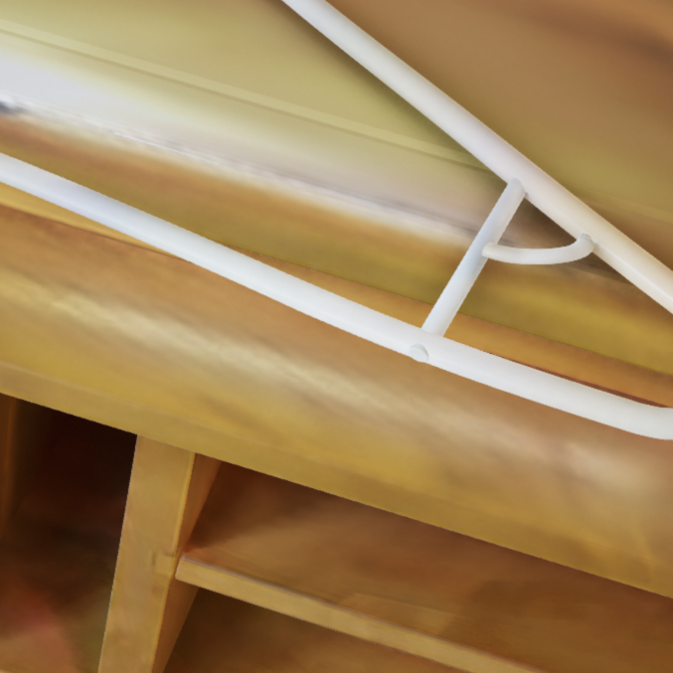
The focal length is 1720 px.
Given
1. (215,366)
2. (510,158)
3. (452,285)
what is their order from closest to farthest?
(452,285)
(510,158)
(215,366)

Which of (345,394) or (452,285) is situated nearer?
(452,285)

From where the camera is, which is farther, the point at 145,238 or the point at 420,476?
the point at 420,476

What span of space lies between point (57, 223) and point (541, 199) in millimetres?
120

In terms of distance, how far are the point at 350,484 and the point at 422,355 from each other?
7.6 cm

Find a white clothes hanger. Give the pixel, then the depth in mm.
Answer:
(21, 174), 358 mm

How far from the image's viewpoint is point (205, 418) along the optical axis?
1.336 ft

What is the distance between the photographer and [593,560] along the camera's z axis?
1.321ft

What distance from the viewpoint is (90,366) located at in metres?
0.410

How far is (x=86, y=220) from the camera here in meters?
0.412

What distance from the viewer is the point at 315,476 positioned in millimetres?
407

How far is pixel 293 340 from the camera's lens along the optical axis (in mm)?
413

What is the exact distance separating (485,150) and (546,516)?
87 millimetres

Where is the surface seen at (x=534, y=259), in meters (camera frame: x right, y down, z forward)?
(0.041, -0.016, 0.353)

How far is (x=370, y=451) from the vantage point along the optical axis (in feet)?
1.332

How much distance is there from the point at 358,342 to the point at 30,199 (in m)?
0.086

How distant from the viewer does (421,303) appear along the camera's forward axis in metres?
0.403

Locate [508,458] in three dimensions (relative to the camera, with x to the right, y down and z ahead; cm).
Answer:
(4.1, 2.9, 40.6)
